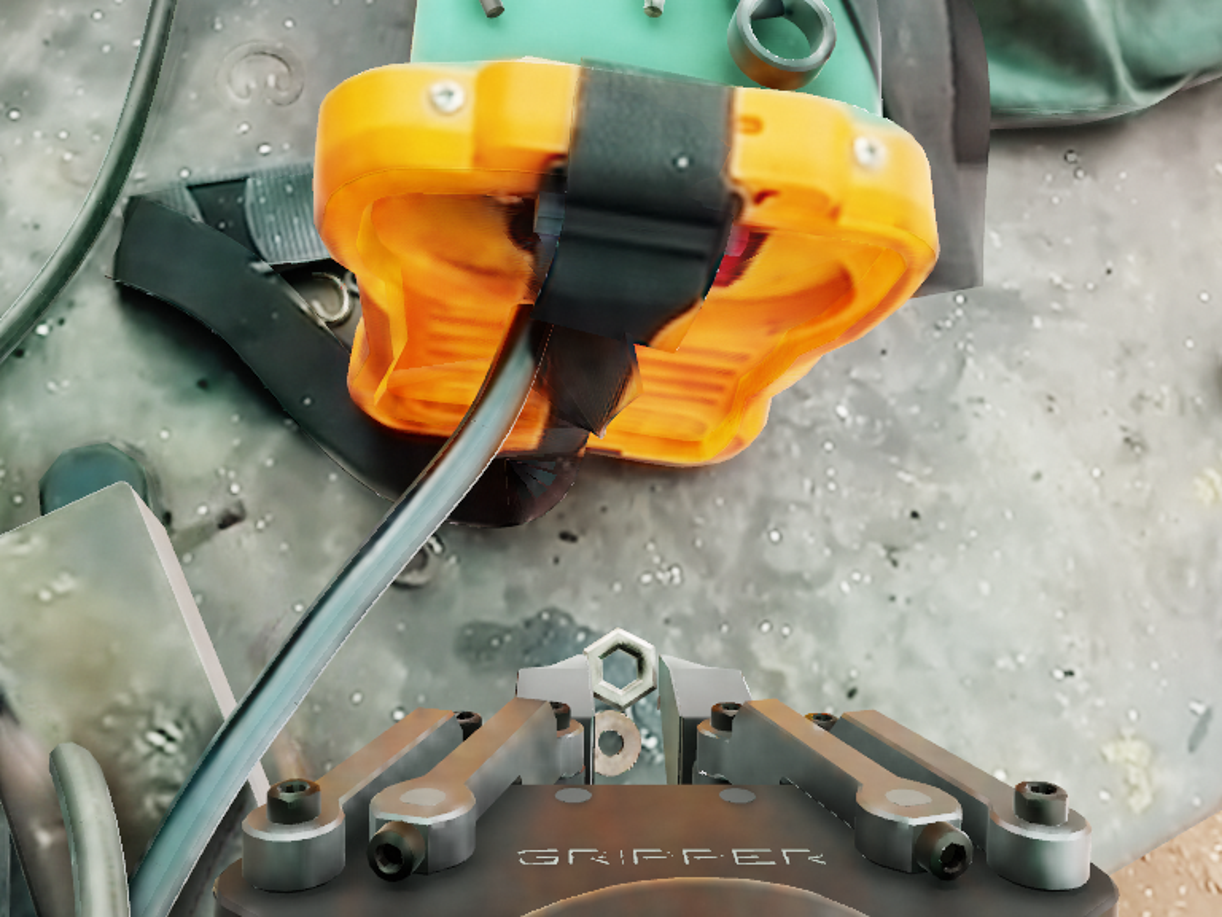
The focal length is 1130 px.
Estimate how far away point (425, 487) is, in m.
0.262
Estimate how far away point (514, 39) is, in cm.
26.1
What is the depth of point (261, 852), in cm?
11.0
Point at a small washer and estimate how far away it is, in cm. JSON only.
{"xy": [618, 768], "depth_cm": 41.8}
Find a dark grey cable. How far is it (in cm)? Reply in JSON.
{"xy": [26, 319], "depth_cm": 38.0}
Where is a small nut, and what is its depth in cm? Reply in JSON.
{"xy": [643, 650], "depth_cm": 22.6}
